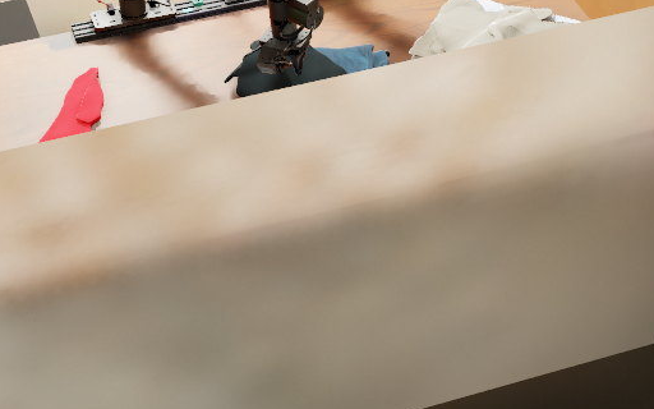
Q1. Could you estimate how far the spot at pixel (460, 15) is from the camera? A rough figure will do. Tell me briefly.
A1. Somewhere near 3.8 m.

Q2. dist the spot at pixel (362, 4) to the spot at pixel (183, 70)? A rough figure will do. Tell me briefly.
A2. Best guess: 0.5 m.

Q3. What's the z-distance of the spot at pixel (341, 40) from the camera? A rough figure will do. Tell me briefly.
A3. 3.8 m.

Q4. Tell me the distance from the camera to the spot at pixel (362, 4). A rough figure will do. Tell me briefly.
A4. 3.9 m from the camera.

Q5. Where along the depth axis is the spot at pixel (373, 46), counting from the camera? A rough figure will do. Tell me briefly.
A5. The depth is 3.7 m.

Q6. How much distance separates the camera from the spot at pixel (235, 42)? A rough figure will do. Tell me briefly.
A6. Around 3.8 m.

Q7. Could you estimate how far the spot at pixel (456, 42) is from the camera? A rough figure will do. Tell me briefly.
A7. 3.8 m or so.

